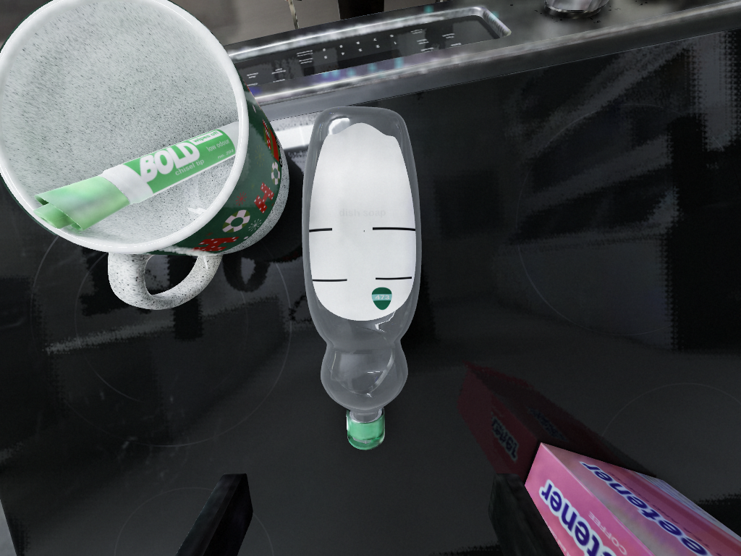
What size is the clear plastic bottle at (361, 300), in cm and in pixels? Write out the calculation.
Real span ≈ 21.2 cm
Opposite edges: (361, 106), (361, 422)
Span in pixels = 422 − 106 = 316 px
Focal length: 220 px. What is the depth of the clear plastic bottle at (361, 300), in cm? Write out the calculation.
Distance from the camera = focal length × real span ÷ span in pixels = 220 × 21.2 ÷ 316 = 14.8 cm
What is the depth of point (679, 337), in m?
0.201
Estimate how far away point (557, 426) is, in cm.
20.4
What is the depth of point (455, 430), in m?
0.203
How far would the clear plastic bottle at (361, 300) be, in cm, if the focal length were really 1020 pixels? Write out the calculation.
Distance from the camera = focal length × real span ÷ span in pixels = 1020 × 21.2 ÷ 316 = 68.4 cm
